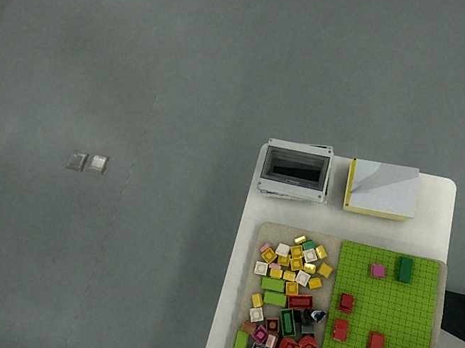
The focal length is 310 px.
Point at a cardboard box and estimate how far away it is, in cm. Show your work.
Position in the image: (390, 190)
Opposite edges: (347, 184), (416, 195)
Apparent size = sqrt((416 - 347)^2 + (195 - 184)^2) = 70 px
Real size: about 18.6 cm
Depth = focal length * real size / apparent size = 310 * 18.6 / 70 = 82.4 cm
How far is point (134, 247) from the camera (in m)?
1.747
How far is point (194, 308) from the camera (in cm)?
162.9
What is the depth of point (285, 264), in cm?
84.7
